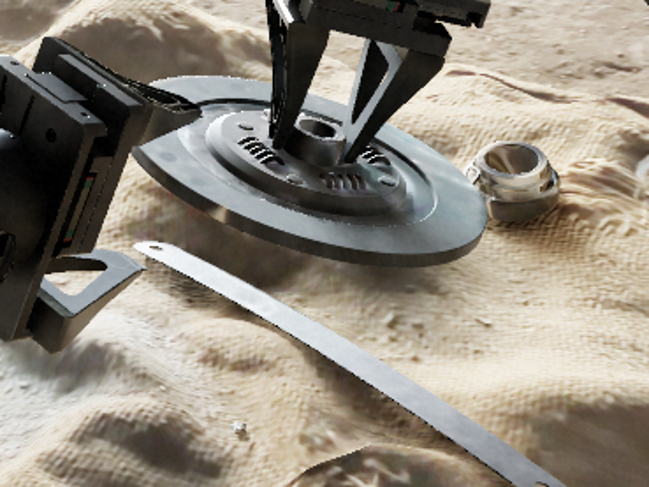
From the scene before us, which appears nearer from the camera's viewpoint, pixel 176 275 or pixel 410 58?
pixel 410 58

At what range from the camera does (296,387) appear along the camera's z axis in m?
1.022

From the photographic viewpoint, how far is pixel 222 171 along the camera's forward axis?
3.205ft

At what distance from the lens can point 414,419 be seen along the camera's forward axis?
1.016 metres

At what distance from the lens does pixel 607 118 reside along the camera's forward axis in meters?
1.267

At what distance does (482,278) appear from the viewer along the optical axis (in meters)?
1.133

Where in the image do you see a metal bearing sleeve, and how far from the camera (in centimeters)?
(519,181), 117.2 centimeters

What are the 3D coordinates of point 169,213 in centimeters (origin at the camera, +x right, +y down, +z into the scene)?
(-8.4, -1.6, 116.5)

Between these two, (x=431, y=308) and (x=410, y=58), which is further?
(x=431, y=308)

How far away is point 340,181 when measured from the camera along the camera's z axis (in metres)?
0.982

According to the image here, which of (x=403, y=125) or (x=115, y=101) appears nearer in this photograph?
(x=115, y=101)

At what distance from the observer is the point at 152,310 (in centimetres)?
109.6

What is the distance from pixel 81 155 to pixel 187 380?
0.232m

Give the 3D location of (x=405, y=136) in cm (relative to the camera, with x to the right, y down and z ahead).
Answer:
(4.1, -5.4, 108.1)

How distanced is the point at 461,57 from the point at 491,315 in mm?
324

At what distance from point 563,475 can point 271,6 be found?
25.4 cm

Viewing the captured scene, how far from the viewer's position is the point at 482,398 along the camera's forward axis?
101.7 centimetres

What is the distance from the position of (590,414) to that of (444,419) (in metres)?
0.070
